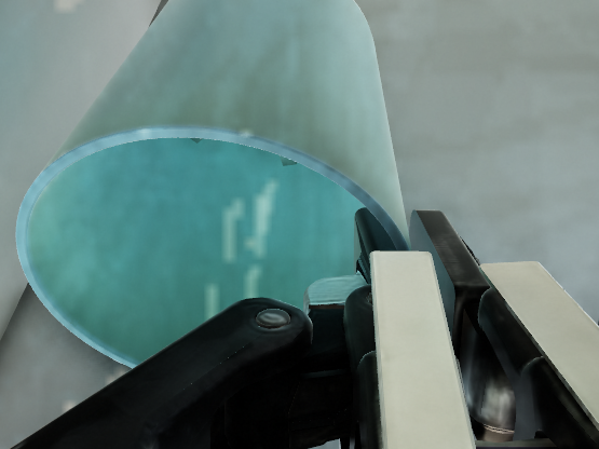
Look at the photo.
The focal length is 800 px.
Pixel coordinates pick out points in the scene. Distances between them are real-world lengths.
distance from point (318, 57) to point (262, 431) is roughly 7 centimetres
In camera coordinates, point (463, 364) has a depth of 14 centimetres.
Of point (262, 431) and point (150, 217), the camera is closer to point (262, 431).
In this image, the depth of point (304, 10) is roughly 17 centimetres.
